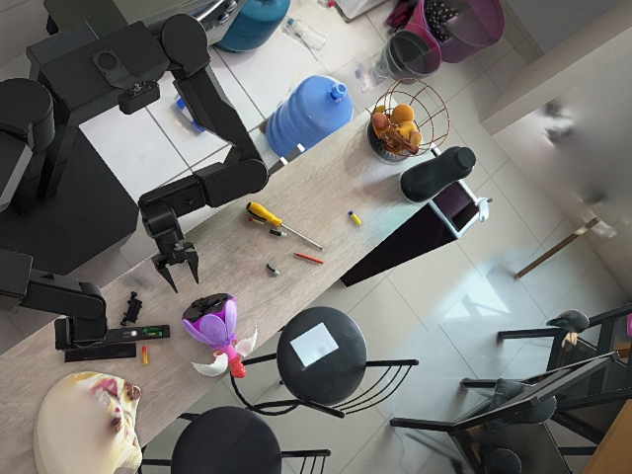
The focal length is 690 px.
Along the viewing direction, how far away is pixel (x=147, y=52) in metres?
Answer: Approximately 1.52 m.
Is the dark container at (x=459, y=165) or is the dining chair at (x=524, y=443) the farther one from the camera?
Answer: The dining chair lies farther out.
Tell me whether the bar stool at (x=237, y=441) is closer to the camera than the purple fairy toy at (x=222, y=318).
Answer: No
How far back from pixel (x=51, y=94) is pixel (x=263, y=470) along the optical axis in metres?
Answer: Depth difference is 0.64 m.
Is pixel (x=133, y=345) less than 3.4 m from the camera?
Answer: Yes
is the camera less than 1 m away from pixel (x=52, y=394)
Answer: No
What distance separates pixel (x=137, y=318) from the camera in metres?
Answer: Estimated at 1.71 m.
